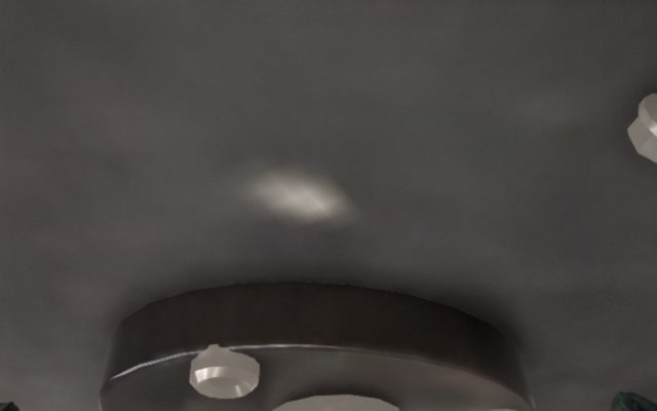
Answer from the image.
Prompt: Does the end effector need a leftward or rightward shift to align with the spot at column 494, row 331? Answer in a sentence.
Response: That's right.

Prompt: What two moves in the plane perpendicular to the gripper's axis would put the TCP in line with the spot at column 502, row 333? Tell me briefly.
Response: Roughly 2.9 cm to the right and 1.3 cm up.

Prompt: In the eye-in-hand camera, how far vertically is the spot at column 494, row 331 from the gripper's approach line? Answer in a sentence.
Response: You need 1.5 cm up.

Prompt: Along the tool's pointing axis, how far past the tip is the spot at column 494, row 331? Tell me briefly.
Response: Close to 0.6 cm.

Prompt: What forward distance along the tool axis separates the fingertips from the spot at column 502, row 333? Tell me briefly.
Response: 0.7 cm in the pointing direction.

